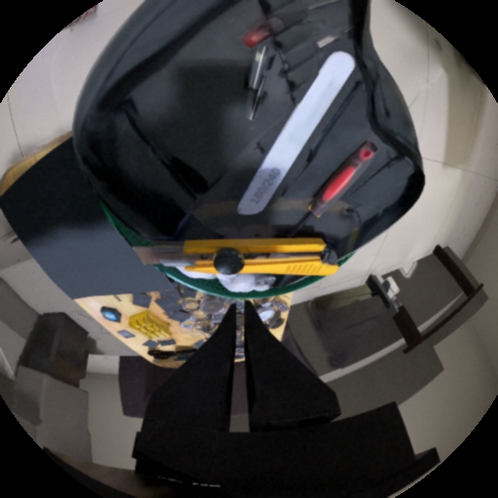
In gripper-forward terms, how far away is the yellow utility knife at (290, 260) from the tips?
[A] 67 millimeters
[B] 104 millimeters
A
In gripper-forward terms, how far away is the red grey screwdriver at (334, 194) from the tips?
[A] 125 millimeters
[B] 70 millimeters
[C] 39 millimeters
B
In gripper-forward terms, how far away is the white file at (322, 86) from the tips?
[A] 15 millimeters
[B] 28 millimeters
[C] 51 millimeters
C
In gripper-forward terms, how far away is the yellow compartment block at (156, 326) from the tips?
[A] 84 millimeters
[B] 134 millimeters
B
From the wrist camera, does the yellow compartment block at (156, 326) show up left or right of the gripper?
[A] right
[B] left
B
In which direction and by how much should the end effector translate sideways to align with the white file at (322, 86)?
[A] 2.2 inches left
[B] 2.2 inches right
B
